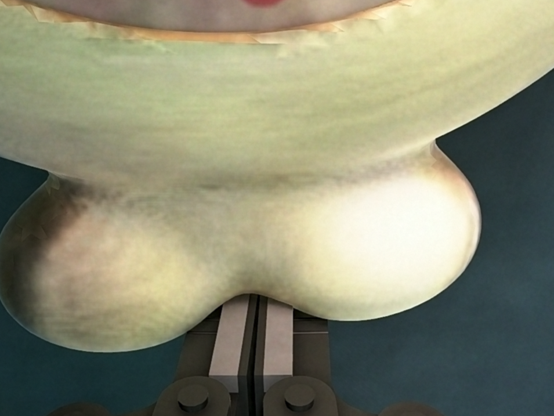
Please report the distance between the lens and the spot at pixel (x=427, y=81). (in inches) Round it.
4 inches.
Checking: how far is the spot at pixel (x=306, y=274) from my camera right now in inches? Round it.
5 inches.
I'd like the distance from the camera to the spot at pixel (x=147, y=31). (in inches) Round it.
4 inches.
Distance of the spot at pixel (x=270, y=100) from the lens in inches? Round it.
4 inches.
